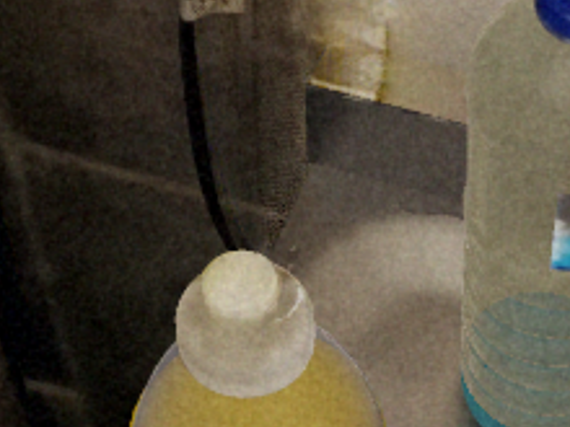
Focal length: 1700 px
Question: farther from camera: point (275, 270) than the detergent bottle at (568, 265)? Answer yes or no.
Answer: no

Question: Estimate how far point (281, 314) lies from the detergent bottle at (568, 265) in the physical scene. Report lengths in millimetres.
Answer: ~161 mm

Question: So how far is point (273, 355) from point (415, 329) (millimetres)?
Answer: ~284 mm

